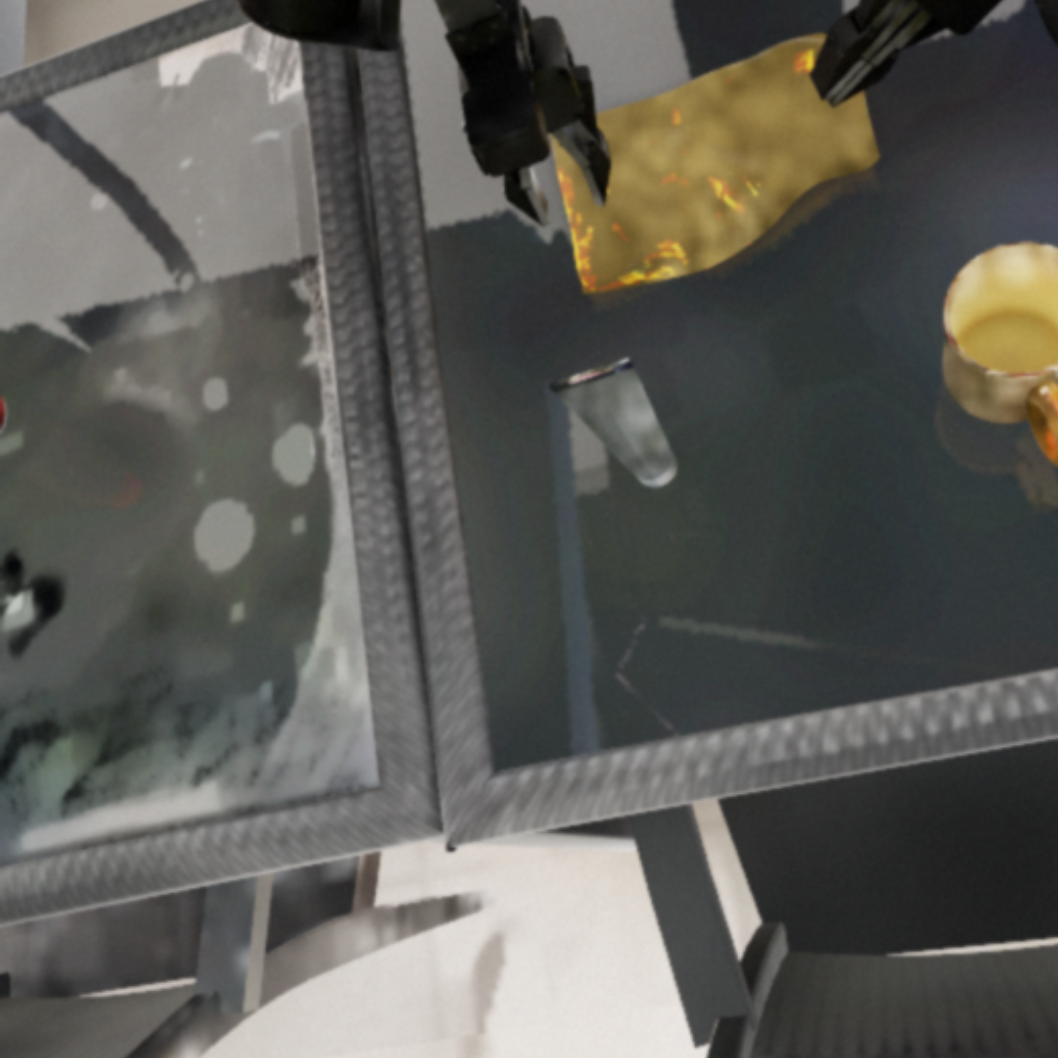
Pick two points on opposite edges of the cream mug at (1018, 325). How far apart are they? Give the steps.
True size ≈ 11.5 cm
Opposite edges: (1007, 422), (1029, 243)
Size in pixels = √((1029 - 1007)² + (422 - 243)²) = 180 px
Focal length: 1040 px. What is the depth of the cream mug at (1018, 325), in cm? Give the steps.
Distance from the camera = focal length × true size / size in pixels = 1040 × 11.5 / 180 = 66.4 cm
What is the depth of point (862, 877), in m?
1.00
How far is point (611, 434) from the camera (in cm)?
69.4
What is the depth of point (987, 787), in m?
1.00
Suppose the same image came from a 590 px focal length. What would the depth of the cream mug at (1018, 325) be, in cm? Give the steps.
Distance from the camera = focal length × true size / size in pixels = 590 × 11.5 / 180 = 37.7 cm
